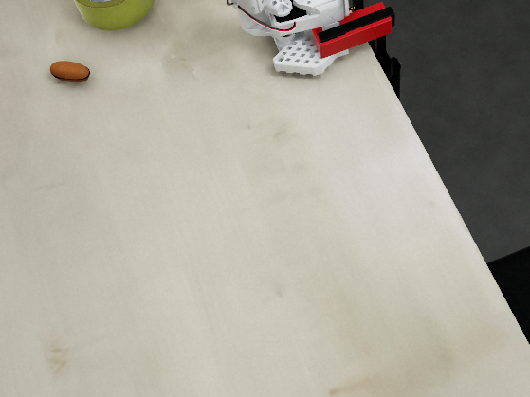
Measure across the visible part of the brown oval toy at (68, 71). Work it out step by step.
True size ≈ 4.9 cm
Edge pixels: (50, 71), (89, 71)
Size in pixels = 89 − 50 = 39 px
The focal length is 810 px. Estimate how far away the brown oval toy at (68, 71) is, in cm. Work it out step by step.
Depth = focal length × true size / size in pixels = 810 × 4.9 / 39 = 101.8 cm
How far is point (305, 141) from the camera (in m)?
0.917
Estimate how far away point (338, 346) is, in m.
0.813
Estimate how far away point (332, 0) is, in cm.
89.8
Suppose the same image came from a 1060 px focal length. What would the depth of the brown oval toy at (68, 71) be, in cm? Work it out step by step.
Depth = focal length × true size / size in pixels = 1060 × 4.9 / 39 = 133.2 cm
